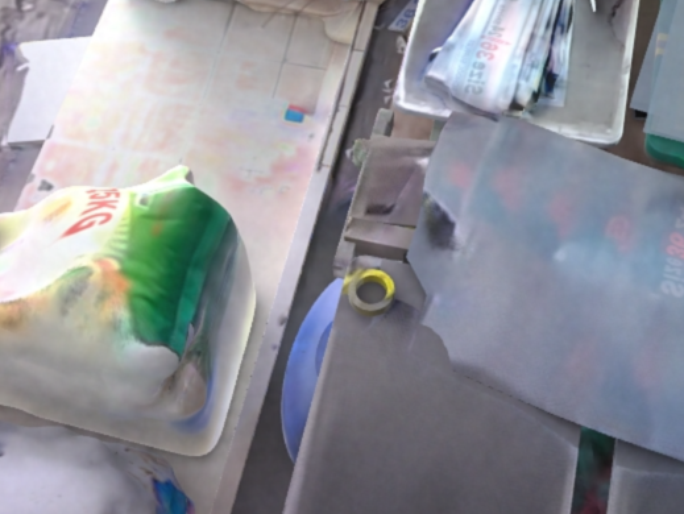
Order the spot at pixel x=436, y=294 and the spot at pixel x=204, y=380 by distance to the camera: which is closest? That's the spot at pixel x=436, y=294.
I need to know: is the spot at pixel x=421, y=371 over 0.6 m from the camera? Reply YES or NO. YES
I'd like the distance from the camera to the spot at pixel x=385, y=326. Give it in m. Its depth is about 1.43 m.
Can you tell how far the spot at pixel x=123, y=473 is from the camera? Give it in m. Approximately 1.81 m.
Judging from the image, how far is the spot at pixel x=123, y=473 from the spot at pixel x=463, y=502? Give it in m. About 0.80 m apart.
